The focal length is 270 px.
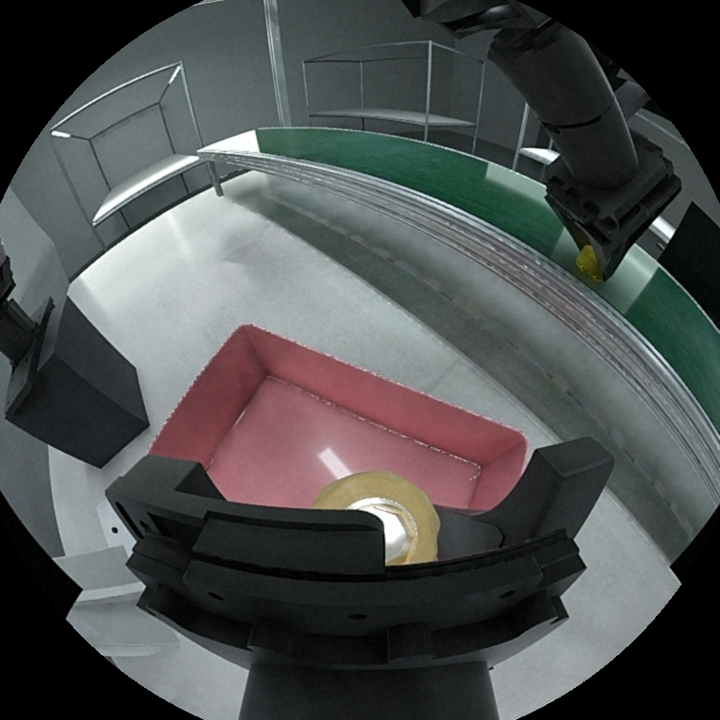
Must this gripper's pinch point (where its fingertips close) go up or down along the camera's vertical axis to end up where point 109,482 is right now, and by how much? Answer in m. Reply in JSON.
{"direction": "down", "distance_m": 0.103}

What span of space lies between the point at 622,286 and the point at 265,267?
0.575m

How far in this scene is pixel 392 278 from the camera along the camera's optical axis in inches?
18.41

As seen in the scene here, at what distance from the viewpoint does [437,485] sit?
275mm

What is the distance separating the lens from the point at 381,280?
1.527 ft

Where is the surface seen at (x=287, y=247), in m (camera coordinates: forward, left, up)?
(0.544, 0.159, 0.248)

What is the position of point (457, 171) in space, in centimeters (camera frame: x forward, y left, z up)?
(30.6, -14.0, 27.2)

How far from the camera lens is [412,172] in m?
0.293

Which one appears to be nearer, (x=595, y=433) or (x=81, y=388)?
(x=81, y=388)

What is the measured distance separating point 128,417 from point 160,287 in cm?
37.2

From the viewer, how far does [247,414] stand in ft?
1.083

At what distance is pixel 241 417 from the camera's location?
0.328m

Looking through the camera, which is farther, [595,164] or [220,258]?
[220,258]

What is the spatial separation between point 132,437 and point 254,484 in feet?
0.752

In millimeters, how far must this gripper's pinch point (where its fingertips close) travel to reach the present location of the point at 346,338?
284

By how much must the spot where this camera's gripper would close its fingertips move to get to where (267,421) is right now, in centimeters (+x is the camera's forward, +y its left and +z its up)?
(18.4, 12.4, 1.2)

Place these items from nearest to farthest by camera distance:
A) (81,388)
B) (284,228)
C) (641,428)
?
1. (81,388)
2. (641,428)
3. (284,228)

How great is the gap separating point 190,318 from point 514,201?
21.83 inches

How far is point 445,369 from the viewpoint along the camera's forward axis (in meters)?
0.361

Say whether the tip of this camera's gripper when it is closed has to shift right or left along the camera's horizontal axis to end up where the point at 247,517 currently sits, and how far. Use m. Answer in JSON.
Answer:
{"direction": "left", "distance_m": 0.024}

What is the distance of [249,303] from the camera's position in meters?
0.449

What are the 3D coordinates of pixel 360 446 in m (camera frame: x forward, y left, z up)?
(0.305, -0.001, -0.101)

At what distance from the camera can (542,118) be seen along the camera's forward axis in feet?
0.272

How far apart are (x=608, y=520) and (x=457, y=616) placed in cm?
42.8

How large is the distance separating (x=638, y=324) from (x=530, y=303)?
1.010 feet

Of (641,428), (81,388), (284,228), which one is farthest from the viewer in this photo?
(284,228)
